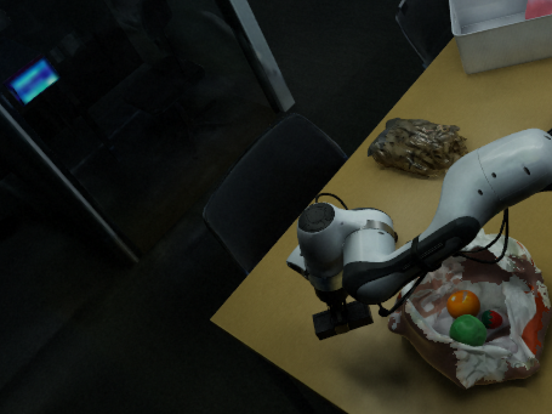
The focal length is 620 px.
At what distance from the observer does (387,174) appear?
178.9 centimetres

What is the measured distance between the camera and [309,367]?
58.06 inches

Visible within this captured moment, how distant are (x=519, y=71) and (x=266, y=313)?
1.067 meters

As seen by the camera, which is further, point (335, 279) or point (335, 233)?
point (335, 279)

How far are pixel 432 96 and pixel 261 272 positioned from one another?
783mm

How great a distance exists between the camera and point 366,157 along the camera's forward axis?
1869 millimetres

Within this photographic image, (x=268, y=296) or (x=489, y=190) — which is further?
(x=268, y=296)

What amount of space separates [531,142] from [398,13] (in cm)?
124.9

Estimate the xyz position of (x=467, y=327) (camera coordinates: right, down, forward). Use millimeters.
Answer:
(403, 253, 1292)

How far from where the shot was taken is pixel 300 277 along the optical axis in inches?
65.52

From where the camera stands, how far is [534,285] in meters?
1.323

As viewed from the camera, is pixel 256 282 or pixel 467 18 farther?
pixel 467 18

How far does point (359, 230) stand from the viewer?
1.110 m

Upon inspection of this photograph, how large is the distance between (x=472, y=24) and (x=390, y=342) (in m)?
1.225

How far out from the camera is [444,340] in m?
1.204

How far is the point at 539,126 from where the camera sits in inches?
66.20

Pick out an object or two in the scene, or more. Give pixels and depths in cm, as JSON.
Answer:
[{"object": "light grey bin", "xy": [484, 34], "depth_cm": 181.1}]

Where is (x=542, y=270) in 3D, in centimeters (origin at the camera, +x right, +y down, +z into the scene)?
(61.3, 14.6, 139.7)
